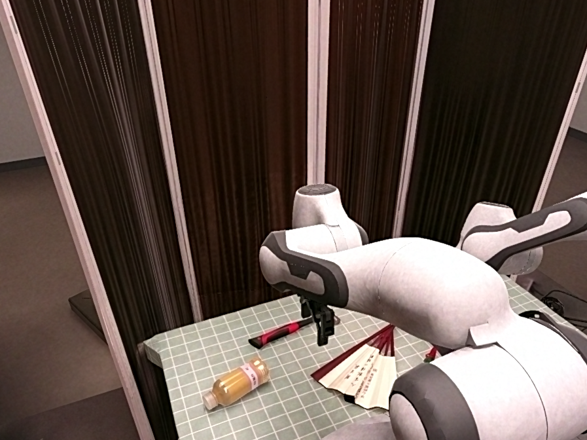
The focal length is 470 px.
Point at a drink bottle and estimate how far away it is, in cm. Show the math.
Pixel: (249, 374)
Edges: (216, 396), (266, 366)
Span in pixels = √((266 − 216)² + (396 − 366)²) = 58 px
Real span ≈ 15.0 cm
Distance from the camera = focal length × real span / span in pixels = 470 × 15.0 / 58 = 121.6 cm
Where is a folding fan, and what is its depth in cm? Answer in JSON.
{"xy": [354, 378], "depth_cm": 124.3}
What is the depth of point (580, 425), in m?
0.412
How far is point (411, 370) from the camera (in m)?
0.435
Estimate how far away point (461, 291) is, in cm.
44.0
